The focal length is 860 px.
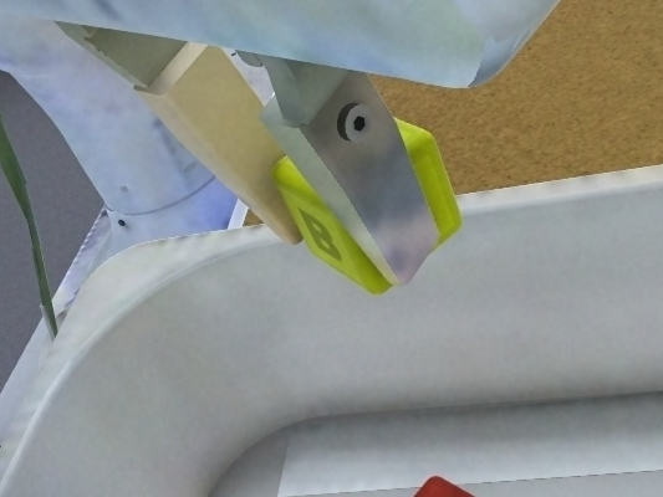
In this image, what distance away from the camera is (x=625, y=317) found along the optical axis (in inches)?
13.48

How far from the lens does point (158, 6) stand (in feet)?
0.468

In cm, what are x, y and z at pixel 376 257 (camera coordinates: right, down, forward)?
(1.1, 0.2, 21.1)

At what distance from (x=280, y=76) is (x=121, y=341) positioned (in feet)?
0.734

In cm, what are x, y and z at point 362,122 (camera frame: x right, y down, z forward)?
(0.6, -2.6, 17.8)

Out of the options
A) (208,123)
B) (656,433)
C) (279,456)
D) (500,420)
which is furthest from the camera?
(279,456)

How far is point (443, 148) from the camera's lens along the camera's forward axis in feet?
1.823

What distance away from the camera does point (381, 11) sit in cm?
10.2

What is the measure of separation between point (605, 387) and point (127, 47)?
25.1cm

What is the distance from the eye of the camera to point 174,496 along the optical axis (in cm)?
37.7

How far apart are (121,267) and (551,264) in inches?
7.16

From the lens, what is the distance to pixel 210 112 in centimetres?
21.6

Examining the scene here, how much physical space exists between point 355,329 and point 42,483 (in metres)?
0.139

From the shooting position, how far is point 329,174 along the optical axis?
18.2 cm

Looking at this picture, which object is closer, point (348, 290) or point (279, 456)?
point (348, 290)

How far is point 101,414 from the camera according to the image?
0.349 meters

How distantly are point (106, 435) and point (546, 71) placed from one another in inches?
15.34

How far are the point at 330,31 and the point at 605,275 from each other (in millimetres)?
246

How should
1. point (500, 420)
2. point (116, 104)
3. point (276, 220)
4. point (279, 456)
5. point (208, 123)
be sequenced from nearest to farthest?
point (208, 123), point (276, 220), point (500, 420), point (279, 456), point (116, 104)

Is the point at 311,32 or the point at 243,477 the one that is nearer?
the point at 311,32

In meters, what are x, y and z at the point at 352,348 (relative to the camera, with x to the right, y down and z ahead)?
(0.009, 0.044, 0.381)

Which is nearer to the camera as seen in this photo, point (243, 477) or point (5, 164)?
point (243, 477)

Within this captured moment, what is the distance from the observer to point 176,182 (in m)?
0.648
